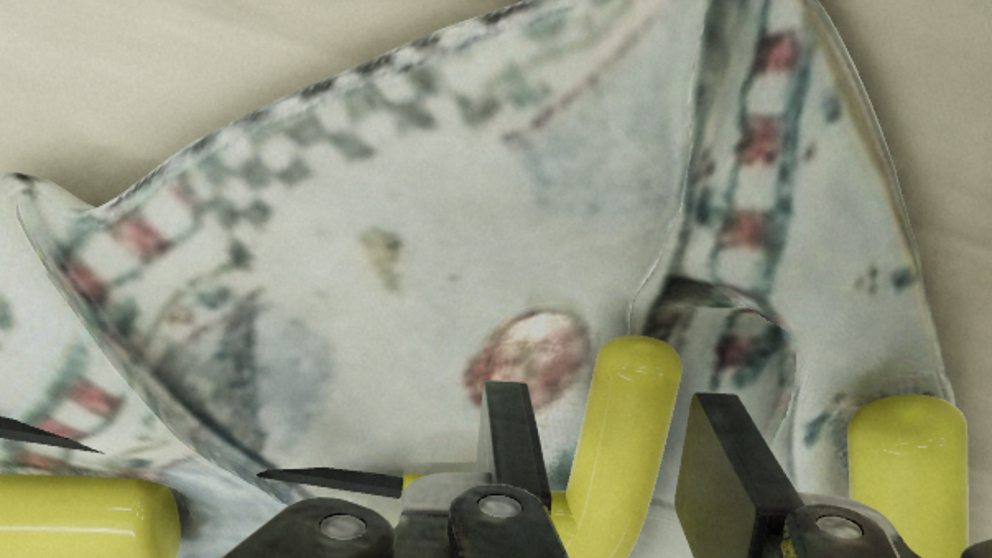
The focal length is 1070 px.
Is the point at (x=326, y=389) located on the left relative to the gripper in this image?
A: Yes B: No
A
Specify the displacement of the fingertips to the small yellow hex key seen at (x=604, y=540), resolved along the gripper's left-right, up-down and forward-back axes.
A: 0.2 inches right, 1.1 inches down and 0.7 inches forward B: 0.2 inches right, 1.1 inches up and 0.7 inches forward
A
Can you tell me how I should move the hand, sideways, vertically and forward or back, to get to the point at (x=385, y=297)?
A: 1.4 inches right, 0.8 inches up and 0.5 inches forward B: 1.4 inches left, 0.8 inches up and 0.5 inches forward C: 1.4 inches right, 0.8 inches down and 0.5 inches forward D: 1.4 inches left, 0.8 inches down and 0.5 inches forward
B
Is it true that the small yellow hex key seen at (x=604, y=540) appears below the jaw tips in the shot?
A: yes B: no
A
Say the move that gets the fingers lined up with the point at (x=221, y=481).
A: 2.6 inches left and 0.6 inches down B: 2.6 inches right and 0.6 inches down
A
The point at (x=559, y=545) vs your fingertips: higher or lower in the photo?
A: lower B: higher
A
